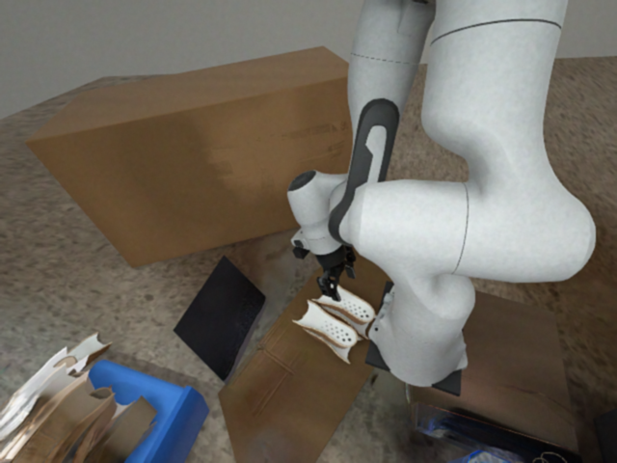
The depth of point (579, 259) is 27.5 cm.
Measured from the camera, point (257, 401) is 71.8 cm away.
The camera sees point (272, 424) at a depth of 67.8 cm.
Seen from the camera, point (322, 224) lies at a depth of 60.7 cm.
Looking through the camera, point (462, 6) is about 25.0 cm away.
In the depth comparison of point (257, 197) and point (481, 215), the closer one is point (481, 215).
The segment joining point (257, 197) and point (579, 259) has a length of 89.7 cm.
